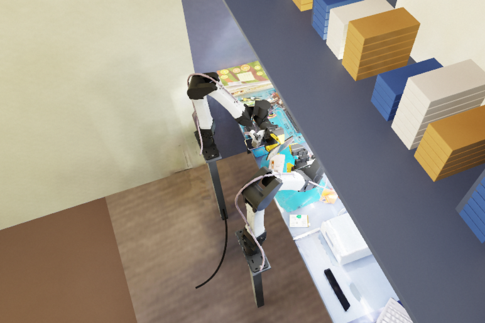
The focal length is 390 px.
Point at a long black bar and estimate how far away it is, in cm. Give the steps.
Position in the image: (328, 274)
Edges: (326, 269), (348, 309)
Span in pixels = √((348 − 326)² + (309 − 269)²) = 46 px
Real span ≈ 17.1 cm
Distance from the camera = focal length × real span / span in pixels = 390 × 17.1 / 46 = 145.0 cm
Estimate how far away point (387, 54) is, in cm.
113.2
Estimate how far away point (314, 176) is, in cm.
149.3
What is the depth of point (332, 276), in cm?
153.5
